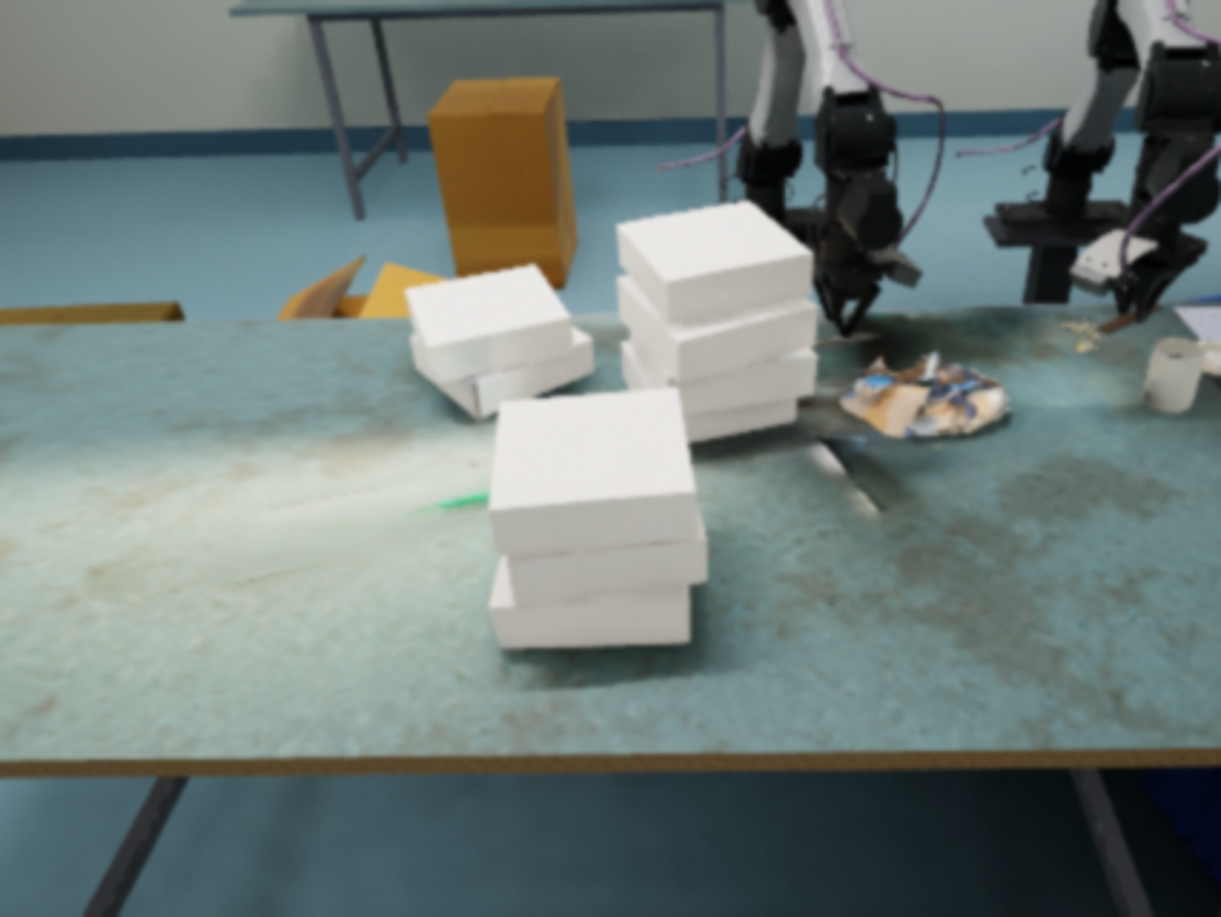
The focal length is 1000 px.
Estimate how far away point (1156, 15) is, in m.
1.060
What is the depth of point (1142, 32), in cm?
108.2
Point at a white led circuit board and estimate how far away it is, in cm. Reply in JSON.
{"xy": [1210, 328], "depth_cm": 131.8}
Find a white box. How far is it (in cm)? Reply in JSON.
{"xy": [574, 574], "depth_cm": 83.7}
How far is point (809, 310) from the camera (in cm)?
107.4
